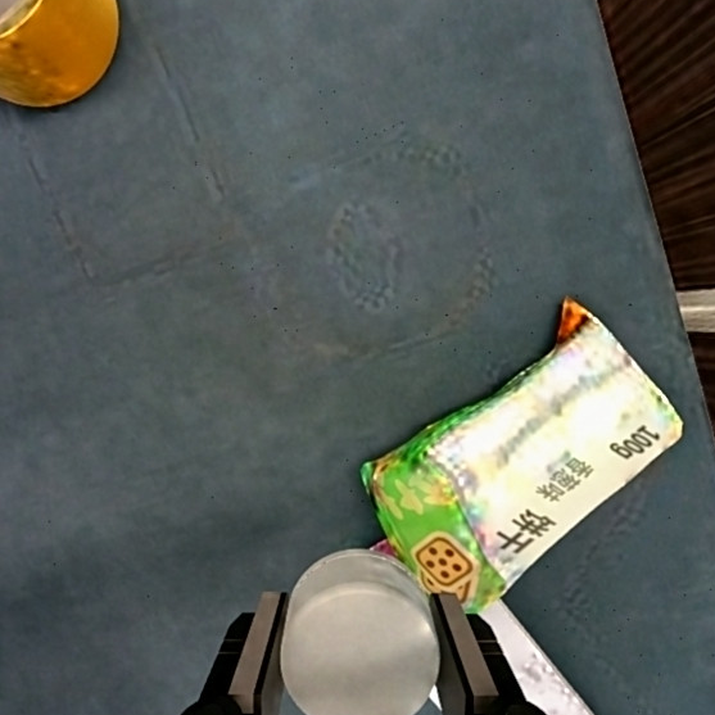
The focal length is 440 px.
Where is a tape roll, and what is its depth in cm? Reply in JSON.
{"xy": [55, 26], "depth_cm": 19.9}
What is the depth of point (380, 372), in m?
0.26
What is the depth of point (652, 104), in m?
0.71
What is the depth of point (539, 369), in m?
0.24
